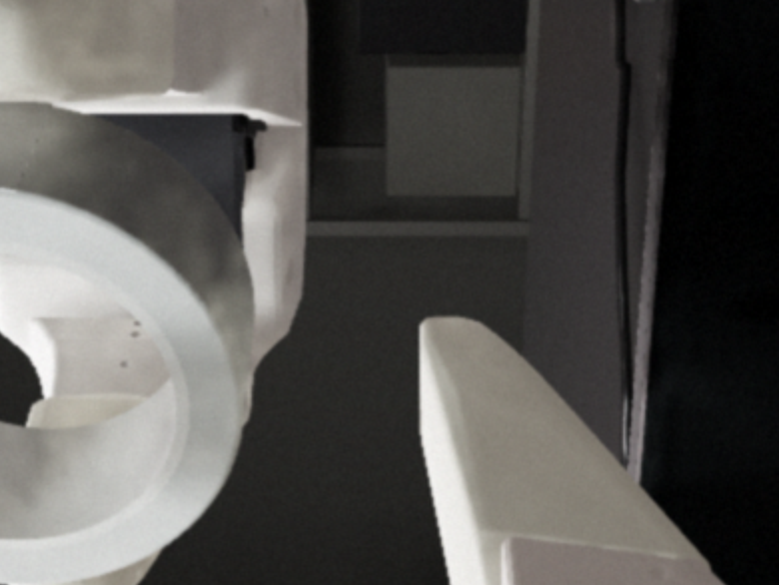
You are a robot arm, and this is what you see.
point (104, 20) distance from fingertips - 3.6 cm
